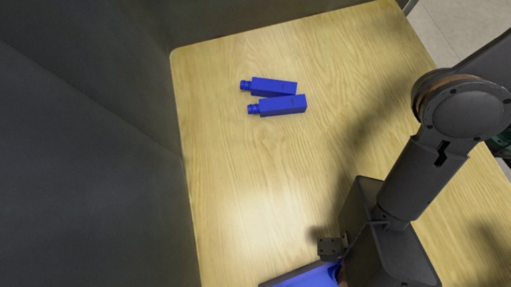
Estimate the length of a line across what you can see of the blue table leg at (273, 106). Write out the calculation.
Real span ~ 12.3 cm
Opposite edges: (247, 109), (306, 103)
Apparent span = sqrt((306 - 247)**2 + (109 - 103)**2) = 59 px
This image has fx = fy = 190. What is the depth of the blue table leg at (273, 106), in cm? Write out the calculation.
Distance = focal length * real span / apparent span = 190 * 12.3 / 59 = 39.6 cm
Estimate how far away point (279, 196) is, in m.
0.38
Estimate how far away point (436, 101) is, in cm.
15.6
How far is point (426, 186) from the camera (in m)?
0.17
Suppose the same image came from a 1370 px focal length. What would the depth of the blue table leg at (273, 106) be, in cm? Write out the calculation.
Distance = focal length * real span / apparent span = 1370 * 12.3 / 59 = 285.6 cm
